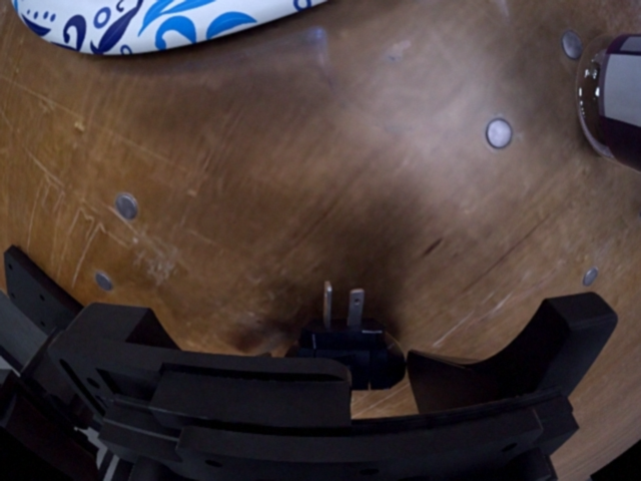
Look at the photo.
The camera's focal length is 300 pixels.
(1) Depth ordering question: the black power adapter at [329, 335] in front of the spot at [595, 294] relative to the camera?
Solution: no
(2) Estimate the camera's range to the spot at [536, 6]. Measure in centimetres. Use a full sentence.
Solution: From the lens, the spot at [536, 6] is about 8 cm away.
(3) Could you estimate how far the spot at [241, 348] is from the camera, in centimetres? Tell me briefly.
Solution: The spot at [241, 348] is at a depth of 18 cm.
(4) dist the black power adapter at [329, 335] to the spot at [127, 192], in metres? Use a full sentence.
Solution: The black power adapter at [329, 335] and the spot at [127, 192] sit about 0.12 m from each other.
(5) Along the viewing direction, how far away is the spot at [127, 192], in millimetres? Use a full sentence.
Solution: Seen from the camera, the spot at [127, 192] lies at a depth of 131 mm.
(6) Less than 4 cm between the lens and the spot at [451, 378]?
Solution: no
